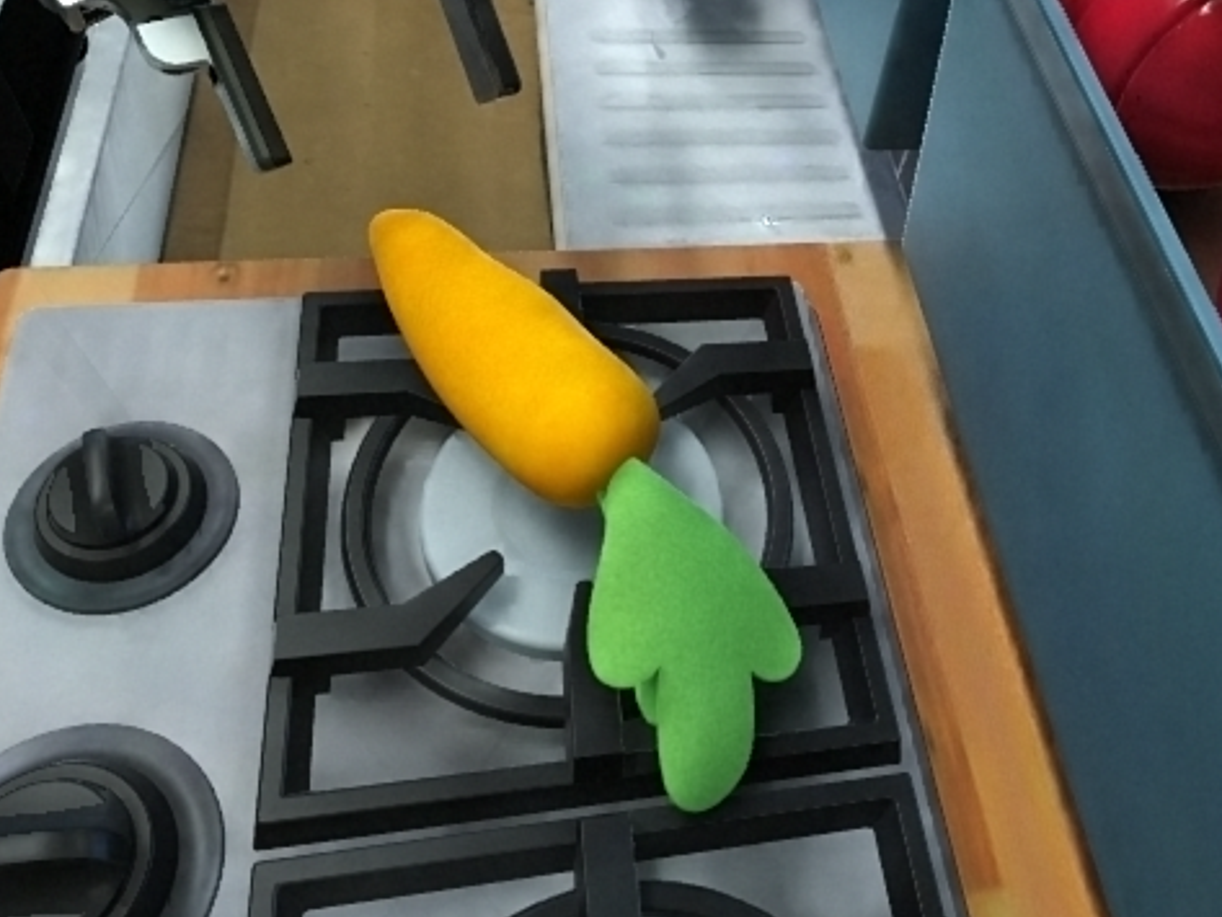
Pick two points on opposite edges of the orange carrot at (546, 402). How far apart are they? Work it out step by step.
Physical span ≈ 14.5 cm
Opposite edges: (433, 214), (751, 741)
Span in the image = √((751 - 433)² + (741 - 214)²) = 616 px
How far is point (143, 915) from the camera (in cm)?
20.8
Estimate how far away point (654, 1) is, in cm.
43.3
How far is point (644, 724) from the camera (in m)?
0.25
